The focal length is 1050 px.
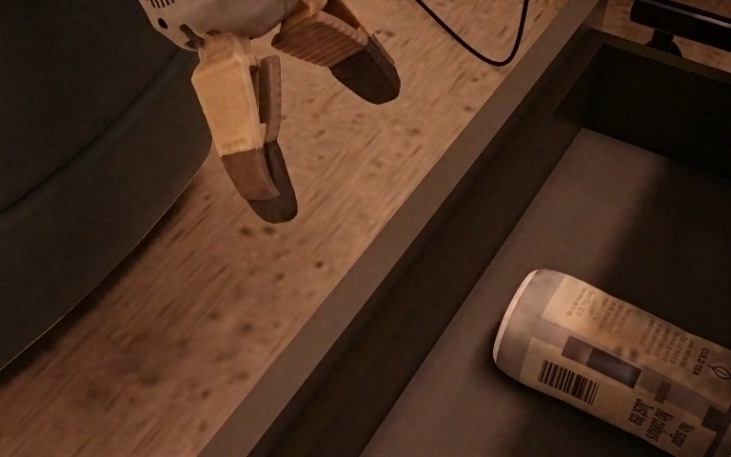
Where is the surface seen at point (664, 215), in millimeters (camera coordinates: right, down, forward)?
(215, -9, 751)

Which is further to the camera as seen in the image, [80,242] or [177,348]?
[177,348]

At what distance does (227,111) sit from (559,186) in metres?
0.30

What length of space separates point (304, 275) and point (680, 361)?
424 mm

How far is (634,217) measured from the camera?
748mm

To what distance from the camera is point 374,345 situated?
549 millimetres

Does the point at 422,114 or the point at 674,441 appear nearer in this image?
the point at 674,441

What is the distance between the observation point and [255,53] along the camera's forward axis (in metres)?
1.17

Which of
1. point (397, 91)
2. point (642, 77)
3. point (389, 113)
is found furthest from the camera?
point (389, 113)

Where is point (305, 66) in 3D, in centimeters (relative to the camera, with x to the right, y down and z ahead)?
(-6.7, -18.0, 116.0)

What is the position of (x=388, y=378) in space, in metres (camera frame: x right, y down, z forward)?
(0.013, 0.084, 0.583)

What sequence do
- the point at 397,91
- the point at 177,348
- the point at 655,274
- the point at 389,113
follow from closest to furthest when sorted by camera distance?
the point at 397,91 → the point at 655,274 → the point at 177,348 → the point at 389,113

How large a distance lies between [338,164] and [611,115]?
0.33 metres

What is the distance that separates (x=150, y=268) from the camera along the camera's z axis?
36.53 inches

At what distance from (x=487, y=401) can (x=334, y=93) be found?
569 mm

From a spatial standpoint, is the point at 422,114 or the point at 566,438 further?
the point at 422,114

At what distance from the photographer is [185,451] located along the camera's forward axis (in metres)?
0.79

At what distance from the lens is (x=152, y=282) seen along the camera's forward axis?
0.92m

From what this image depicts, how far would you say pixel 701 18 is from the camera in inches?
42.85

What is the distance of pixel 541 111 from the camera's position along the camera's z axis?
0.70 metres

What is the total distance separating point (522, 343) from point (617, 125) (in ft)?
0.90

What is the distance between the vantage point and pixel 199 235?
0.96m

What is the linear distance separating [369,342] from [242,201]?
0.47 m
